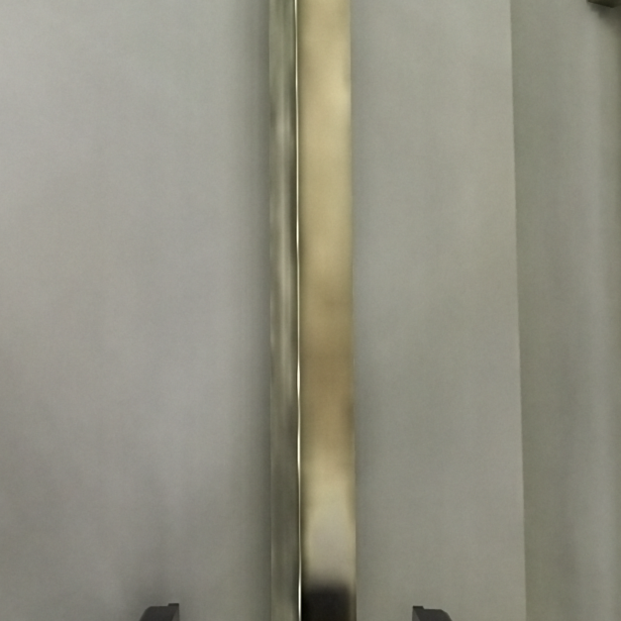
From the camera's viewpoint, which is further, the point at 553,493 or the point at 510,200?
the point at 553,493

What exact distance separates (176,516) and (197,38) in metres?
0.099

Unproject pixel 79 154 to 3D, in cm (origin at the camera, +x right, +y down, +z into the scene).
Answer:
(-4.5, -3.1, 19.2)

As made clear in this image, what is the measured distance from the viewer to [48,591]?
0.614ft

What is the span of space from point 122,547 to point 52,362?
39 mm

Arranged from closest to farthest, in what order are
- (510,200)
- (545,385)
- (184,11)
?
(184,11) < (510,200) < (545,385)

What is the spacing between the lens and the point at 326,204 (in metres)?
0.187

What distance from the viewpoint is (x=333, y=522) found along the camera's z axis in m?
0.186

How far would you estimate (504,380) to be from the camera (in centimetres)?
25.2

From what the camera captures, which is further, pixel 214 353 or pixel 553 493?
pixel 553 493

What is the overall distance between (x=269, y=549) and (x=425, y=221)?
0.085m

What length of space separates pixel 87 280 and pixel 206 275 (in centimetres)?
2.6

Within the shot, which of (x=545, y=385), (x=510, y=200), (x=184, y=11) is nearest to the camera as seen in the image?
(x=184, y=11)

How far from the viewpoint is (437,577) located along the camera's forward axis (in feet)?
0.781

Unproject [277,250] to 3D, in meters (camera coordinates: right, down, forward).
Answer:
(-0.006, -0.012, 0.189)

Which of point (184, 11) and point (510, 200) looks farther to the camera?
point (510, 200)

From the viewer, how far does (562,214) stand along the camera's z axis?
32.0 centimetres

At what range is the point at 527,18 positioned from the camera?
0.315m

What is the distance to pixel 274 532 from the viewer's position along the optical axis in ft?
0.619

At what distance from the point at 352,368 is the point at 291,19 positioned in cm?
6.7

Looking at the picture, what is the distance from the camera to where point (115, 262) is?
0.196 meters

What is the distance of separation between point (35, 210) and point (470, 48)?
0.398ft

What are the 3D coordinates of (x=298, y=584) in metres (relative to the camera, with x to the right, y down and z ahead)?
(-0.002, 0.049, 0.182)
